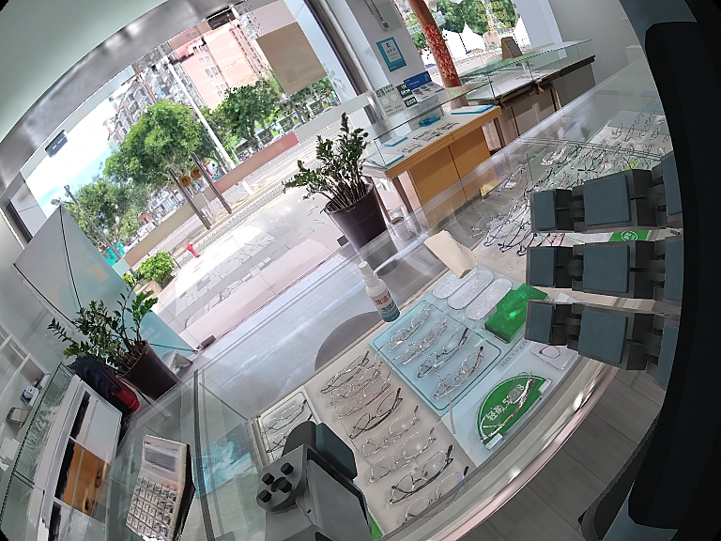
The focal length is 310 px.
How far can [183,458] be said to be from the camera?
1.230 feet

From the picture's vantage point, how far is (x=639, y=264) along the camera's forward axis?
0.097 metres

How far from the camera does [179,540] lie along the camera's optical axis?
0.924 feet

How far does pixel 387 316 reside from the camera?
1.568 feet

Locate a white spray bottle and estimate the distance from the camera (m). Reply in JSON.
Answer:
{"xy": [375, 293], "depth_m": 0.452}

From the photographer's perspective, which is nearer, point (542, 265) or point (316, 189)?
point (542, 265)

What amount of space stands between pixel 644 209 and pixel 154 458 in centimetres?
70.7

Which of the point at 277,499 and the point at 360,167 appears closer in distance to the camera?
the point at 277,499

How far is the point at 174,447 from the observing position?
0.396m

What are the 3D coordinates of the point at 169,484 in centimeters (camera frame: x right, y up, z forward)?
(-32.3, -36.1, 35.6)

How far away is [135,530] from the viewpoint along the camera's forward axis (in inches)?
11.64

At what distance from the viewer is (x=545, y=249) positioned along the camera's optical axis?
15.5 cm

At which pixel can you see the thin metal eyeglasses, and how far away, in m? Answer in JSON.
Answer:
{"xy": [346, 374], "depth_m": 0.405}

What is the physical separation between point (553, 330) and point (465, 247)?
0.416m

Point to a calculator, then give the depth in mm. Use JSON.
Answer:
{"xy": [171, 497], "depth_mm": 329}

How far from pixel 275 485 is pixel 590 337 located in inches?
5.96

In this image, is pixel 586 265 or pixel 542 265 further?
pixel 542 265

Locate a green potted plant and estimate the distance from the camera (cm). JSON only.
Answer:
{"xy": [346, 208], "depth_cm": 187.8}

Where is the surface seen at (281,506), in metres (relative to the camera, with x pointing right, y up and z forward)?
(-0.022, -0.065, 0.064)

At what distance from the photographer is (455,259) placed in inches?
20.35

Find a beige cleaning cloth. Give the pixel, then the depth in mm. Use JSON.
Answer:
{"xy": [450, 246], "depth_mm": 551}

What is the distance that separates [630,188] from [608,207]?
1.5cm
